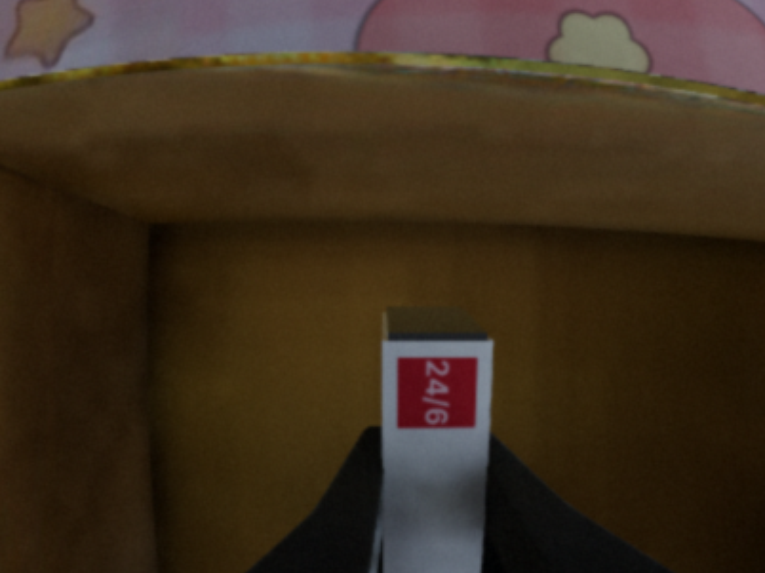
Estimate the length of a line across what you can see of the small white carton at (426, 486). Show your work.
Physical size ≈ 1.4 cm
Edge pixels: (384, 486), (485, 486)
Size in pixels = 485 − 384 = 101 px
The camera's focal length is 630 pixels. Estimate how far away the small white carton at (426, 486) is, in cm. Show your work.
Depth = focal length × physical size / size in pixels = 630 × 1.4 / 101 = 8.7 cm
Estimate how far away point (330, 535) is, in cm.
6.5
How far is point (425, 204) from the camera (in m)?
0.15
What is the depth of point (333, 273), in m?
0.18
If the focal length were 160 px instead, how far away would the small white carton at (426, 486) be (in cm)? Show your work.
Depth = focal length × physical size / size in pixels = 160 × 1.4 / 101 = 2.2 cm
